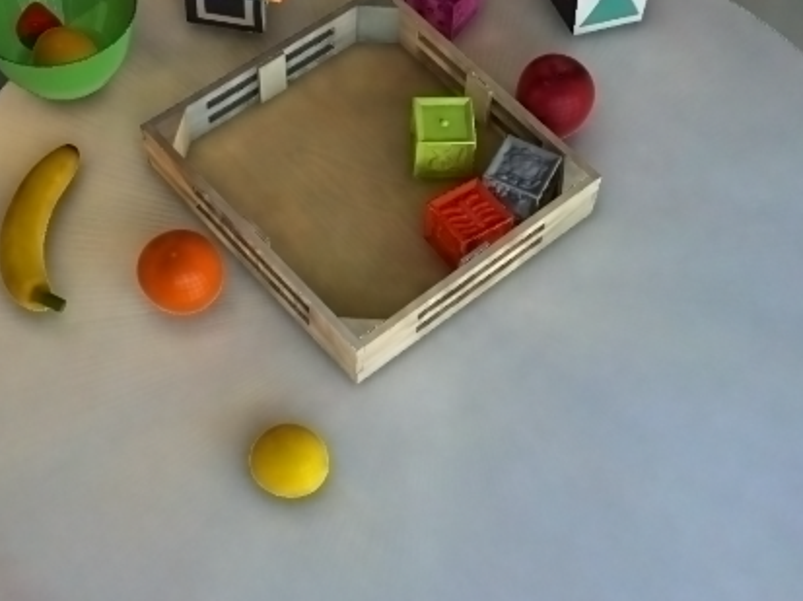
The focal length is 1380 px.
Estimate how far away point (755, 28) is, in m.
1.403
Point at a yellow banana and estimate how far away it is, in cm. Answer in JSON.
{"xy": [14, 246], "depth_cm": 116.7}
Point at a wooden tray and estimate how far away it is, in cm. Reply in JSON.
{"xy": [280, 148], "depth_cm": 127.8}
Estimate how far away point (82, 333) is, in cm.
116.8
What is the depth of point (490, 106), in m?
1.286
